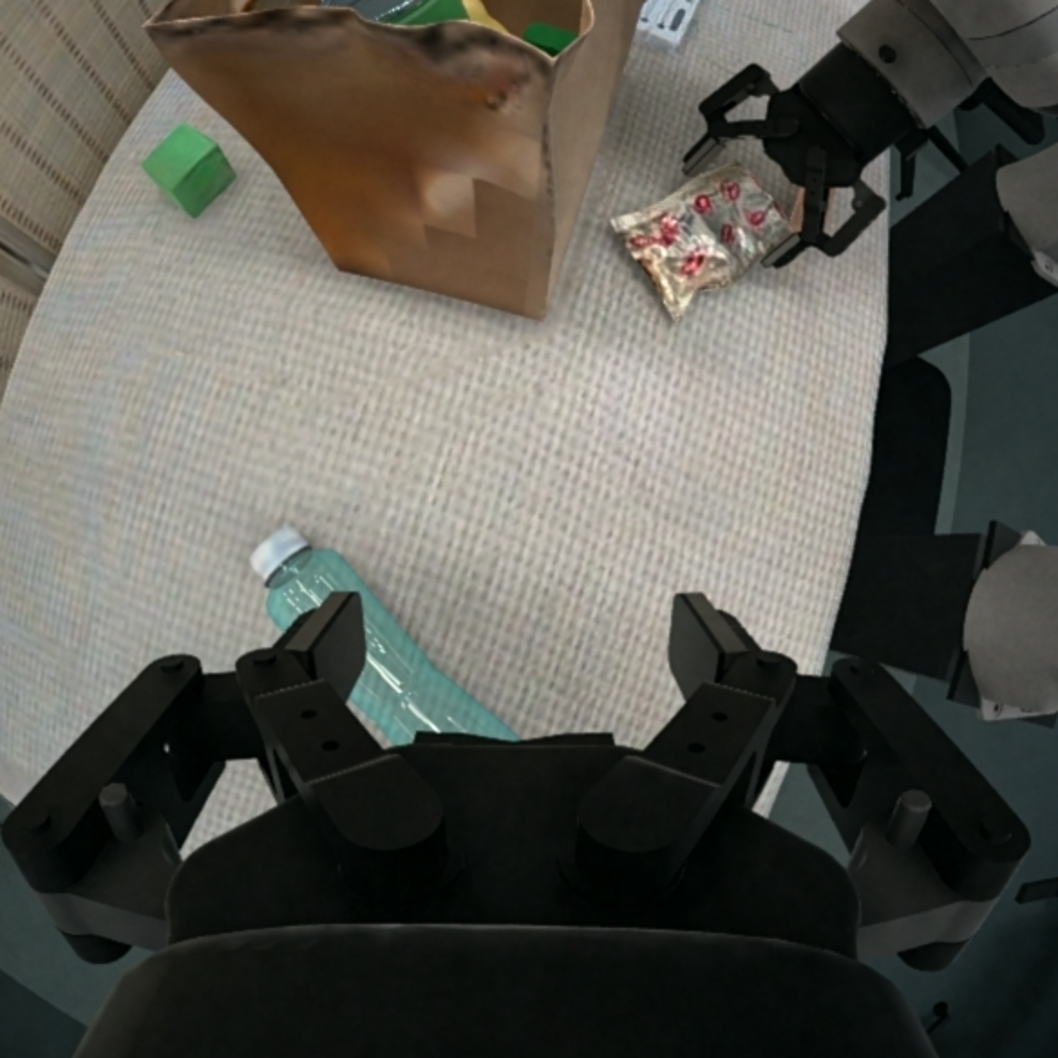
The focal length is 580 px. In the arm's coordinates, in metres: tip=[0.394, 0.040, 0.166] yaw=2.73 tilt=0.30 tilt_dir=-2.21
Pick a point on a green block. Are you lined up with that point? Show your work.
Green block: at (181, 178)
Where the gripper would land: (495, 573)
Offset right in the image ~ -0.243 m
Offset up in the image ~ 0.287 m
Image right, in the arm's axes = (cos(yaw), sin(yaw)) = (cos(2.73), sin(2.73)) = (-0.916, 0.400)
Image up, in the arm's axes = (-sin(yaw), cos(yaw)) = (-0.400, -0.916)
Move = offset right * image right + offset up * image up = -0.243 * (-0.916, 0.400) + 0.287 * (-0.400, -0.916) = (0.108, -0.360) m
Target = tip + move = (0.394, 0.040) + (0.108, -0.360) = (0.502, -0.320) m
Distance to move = sqrt(0.108**2 + (-0.360)**2) = 0.376 m
Lined up (within 0.02 m)? 0.376 >= 0.02, so no
